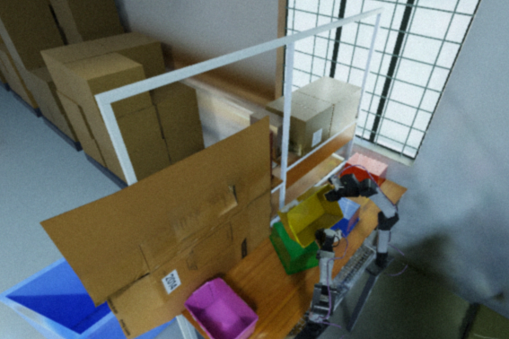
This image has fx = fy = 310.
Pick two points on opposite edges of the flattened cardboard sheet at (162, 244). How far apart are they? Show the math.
Physical span ≈ 99.0 cm
Edge pixels: (81, 283), (270, 194)
Apparent span = sqrt((270 - 81)^2 + (283 - 194)^2) = 209 px
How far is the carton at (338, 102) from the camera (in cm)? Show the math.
Physical span ≈ 40.0 cm
Edge pixels: (321, 77), (351, 122)
Apparent span = sqrt((351 - 321)^2 + (122 - 77)^2) = 54 px
Depth = focal length * physical span / apparent span = 310 * 40.0 / 54 = 229.6 cm
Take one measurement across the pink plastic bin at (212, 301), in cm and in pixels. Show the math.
Physical span ≈ 22.6 cm
Edge pixels: (203, 330), (239, 297)
Apparent span = sqrt((239 - 203)^2 + (330 - 297)^2) = 49 px
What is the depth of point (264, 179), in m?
1.668
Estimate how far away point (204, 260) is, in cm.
156.9
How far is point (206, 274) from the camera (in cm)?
164.0
